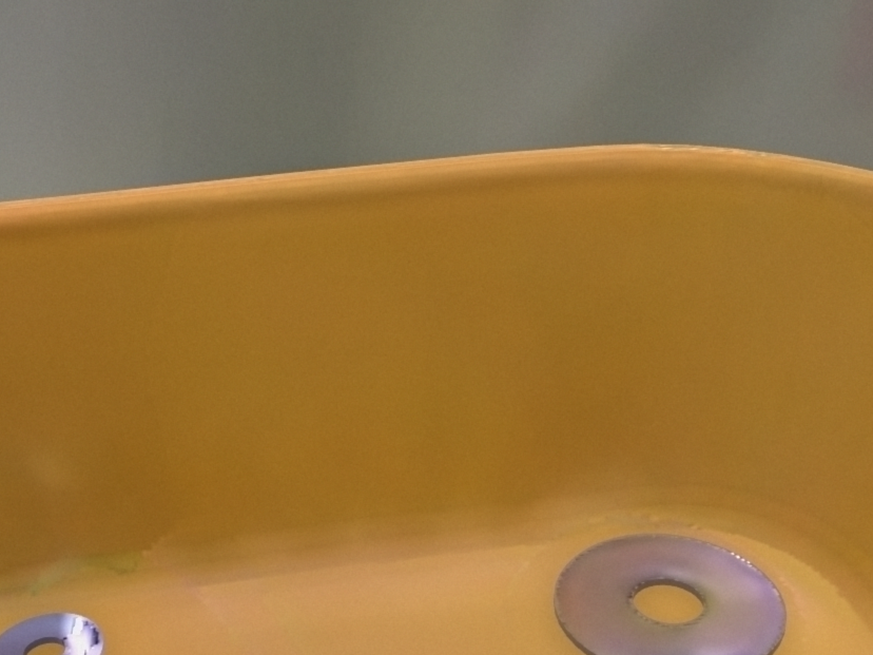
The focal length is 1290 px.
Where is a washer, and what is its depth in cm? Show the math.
Position in the image: (718, 646)
Edge pixels: (553, 592), (785, 625)
Span in pixels = √((785 - 553)² + (625 - 592)²) = 234 px
Actual span ≈ 3.3 cm
Distance = focal length · actual span / span in pixels = 1290 · 3.3 / 234 = 18.2 cm
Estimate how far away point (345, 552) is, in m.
0.20
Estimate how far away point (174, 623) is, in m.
0.19
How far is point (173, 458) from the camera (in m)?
0.19
